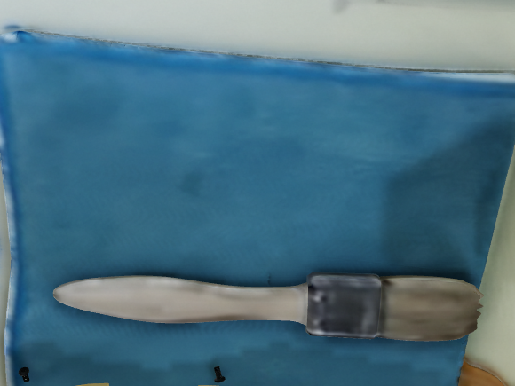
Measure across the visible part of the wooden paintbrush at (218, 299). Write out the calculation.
True size: about 16.1 cm
Opposite edges: (53, 293), (476, 310)
Size in pixels = sqrt((476 - 53)^2 + (310 - 293)^2) = 423 px
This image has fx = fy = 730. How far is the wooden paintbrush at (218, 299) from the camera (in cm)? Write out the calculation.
Depth = focal length * true size / size in pixels = 730 * 16.1 / 423 = 27.8 cm
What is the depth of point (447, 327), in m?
0.274
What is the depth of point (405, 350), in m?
0.289
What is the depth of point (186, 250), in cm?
28.6
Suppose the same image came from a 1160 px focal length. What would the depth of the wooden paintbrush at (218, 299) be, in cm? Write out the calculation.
Depth = focal length * true size / size in pixels = 1160 * 16.1 / 423 = 44.2 cm
